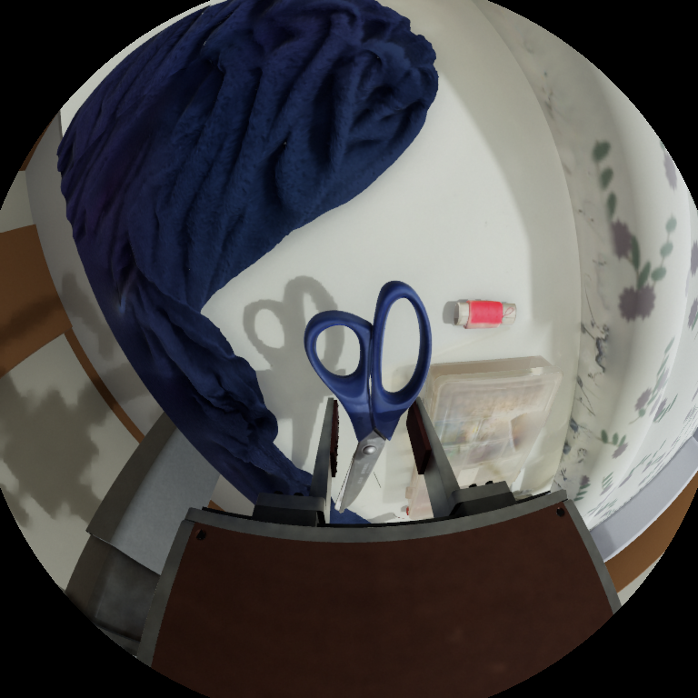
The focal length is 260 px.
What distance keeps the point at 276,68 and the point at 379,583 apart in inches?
8.62

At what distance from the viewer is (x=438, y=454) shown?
0.364 ft

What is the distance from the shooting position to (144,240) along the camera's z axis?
0.122 m

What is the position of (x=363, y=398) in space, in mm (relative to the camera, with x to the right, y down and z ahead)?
(8, 28, 143)

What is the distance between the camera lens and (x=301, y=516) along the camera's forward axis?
0.251 ft

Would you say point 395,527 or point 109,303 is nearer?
point 395,527

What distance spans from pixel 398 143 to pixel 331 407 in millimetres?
163

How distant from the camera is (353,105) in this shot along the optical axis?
0.091 metres

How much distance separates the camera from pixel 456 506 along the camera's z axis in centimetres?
8.1

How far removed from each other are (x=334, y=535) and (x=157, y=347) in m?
0.199

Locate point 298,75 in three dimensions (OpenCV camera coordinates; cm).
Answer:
(-2.7, -14.8, 8.2)

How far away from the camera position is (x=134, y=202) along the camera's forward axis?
0.353ft

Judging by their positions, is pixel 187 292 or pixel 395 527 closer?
pixel 395 527

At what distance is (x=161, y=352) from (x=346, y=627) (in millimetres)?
222

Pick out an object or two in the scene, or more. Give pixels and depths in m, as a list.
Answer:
- navy blue cloth (304, 144): 0.106 m
- pink thread spool (469, 316): 0.170 m
- blue handled scissors (377, 411): 0.147 m

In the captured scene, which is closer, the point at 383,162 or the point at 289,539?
the point at 289,539

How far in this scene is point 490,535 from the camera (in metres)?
0.062

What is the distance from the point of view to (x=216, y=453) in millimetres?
237
